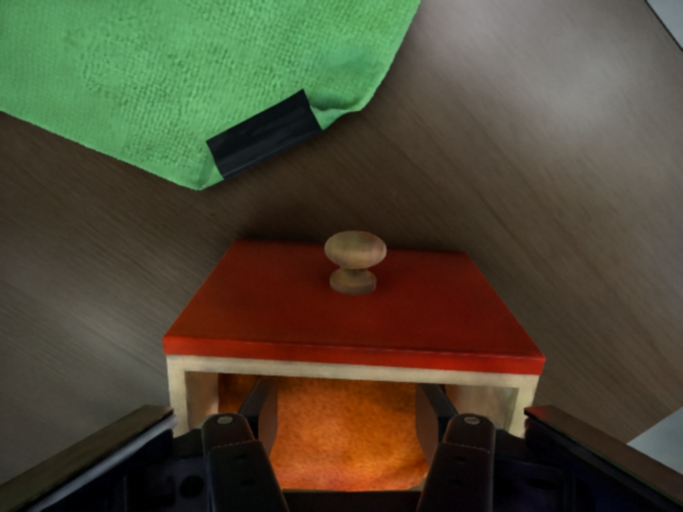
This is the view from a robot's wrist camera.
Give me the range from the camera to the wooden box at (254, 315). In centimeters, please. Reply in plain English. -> Maybe 13.9 cm.
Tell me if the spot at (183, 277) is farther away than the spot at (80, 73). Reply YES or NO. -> YES
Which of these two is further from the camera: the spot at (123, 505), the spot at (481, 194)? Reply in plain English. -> The spot at (481, 194) is the more distant one.
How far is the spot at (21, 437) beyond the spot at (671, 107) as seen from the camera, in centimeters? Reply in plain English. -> It's 7.4 cm farther away.
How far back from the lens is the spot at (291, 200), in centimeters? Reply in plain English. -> The depth is 20.1 cm.
